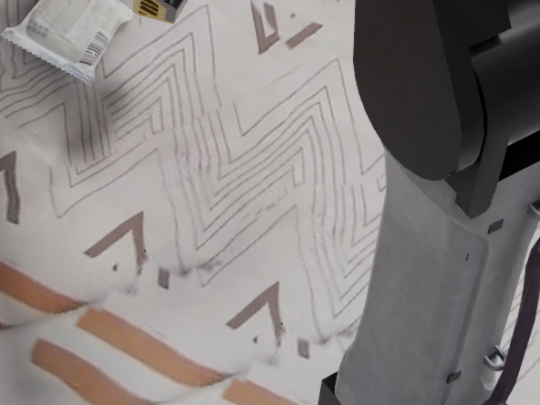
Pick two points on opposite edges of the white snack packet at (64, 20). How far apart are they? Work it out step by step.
True size ≈ 5.1 cm
Edge pixels: (39, 0), (104, 51)
Size in pixels = √((104 - 39)² + (51 - 0)²) = 83 px
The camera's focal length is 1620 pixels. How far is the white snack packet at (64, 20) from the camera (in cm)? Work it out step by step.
Depth = focal length × true size / size in pixels = 1620 × 5.1 / 83 = 99.5 cm
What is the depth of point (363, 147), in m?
0.99
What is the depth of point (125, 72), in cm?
98.6
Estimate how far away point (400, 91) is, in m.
0.58
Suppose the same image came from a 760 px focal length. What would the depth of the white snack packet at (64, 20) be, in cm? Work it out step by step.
Depth = focal length × true size / size in pixels = 760 × 5.1 / 83 = 46.7 cm
